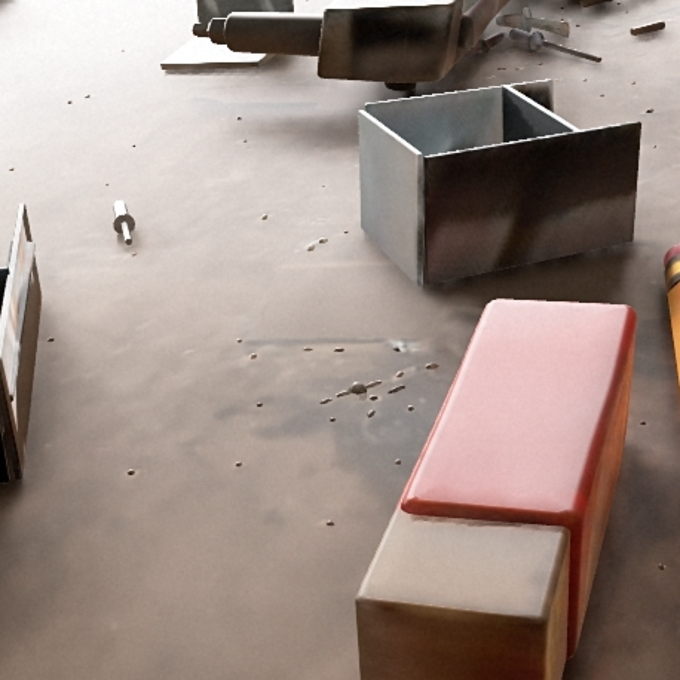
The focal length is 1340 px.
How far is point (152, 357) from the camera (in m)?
0.297
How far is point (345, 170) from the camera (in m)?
0.386
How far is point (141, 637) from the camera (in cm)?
21.3
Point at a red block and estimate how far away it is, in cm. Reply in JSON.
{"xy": [466, 532], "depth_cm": 18.3}
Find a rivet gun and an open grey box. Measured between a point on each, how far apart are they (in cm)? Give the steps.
Rivet gun: pixel (431, 12), depth ≈ 41.6 cm
Open grey box: pixel (465, 144), depth ≈ 34.3 cm
Offset across the image ≈ 6.3 cm
Depth offset = 41.6 - 34.3 = 7.3 cm
Total distance = √(offset across the image² + depth offset²) = √(6.3² + 7.3²) = 9.6 cm
